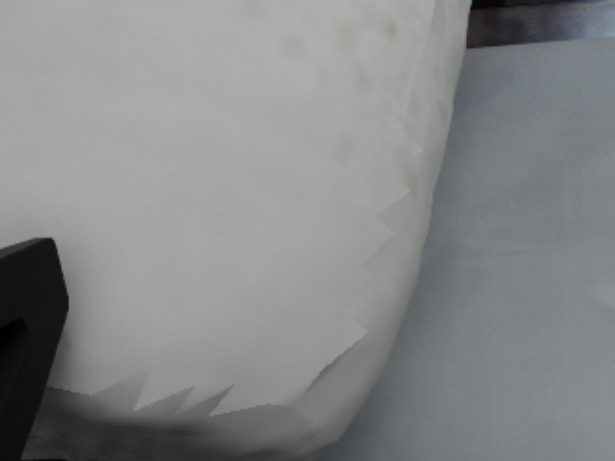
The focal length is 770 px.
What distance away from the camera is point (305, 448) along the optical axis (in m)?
0.170

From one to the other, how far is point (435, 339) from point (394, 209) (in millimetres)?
85

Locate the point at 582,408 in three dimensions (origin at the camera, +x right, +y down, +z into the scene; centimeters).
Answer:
(8.4, 5.4, 23.0)

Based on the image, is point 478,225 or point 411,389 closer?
point 411,389

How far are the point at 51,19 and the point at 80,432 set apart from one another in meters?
0.082

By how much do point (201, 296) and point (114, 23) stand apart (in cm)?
5.6

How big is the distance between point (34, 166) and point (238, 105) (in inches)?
1.54

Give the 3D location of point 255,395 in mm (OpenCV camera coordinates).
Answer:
(-10, 32, 152)

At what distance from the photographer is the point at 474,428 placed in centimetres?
23.0

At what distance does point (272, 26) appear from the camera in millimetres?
158

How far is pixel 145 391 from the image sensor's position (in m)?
0.145

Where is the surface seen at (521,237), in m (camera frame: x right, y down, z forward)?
(0.073, 0.002, 0.257)

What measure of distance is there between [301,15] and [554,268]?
0.136 metres

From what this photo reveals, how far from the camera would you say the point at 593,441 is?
225mm

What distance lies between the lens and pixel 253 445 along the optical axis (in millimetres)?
160

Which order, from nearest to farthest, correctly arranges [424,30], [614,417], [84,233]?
[84,233]
[424,30]
[614,417]

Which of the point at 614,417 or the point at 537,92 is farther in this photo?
the point at 537,92

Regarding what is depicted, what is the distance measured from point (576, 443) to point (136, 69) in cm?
16.6

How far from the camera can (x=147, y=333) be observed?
143 mm

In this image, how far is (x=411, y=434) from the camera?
0.231 metres

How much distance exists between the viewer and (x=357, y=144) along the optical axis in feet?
0.536

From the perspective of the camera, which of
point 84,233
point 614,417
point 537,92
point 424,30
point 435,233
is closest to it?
point 84,233
